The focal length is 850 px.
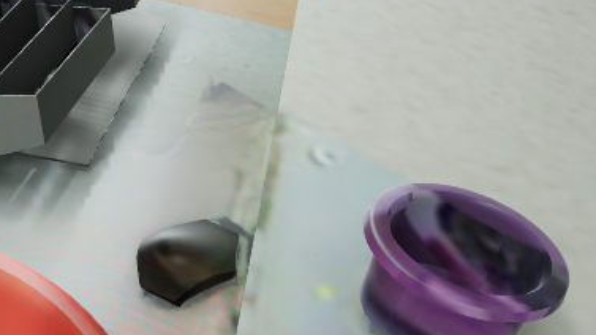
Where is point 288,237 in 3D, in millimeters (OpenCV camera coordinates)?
(-6, 44, 538)

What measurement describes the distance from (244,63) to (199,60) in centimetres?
4.0

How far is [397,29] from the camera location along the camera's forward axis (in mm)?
884

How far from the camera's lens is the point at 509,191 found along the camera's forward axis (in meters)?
0.66

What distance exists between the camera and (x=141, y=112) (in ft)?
2.04

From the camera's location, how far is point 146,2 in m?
0.80

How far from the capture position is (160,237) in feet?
1.57

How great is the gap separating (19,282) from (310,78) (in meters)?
0.44

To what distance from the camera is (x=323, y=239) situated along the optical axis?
54.6 cm

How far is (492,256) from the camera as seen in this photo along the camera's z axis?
51.9 cm

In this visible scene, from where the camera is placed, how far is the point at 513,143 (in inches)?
28.56

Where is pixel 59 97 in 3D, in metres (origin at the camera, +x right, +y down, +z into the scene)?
(-0.136, -0.040, 0.472)

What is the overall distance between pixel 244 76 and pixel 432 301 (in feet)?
1.09
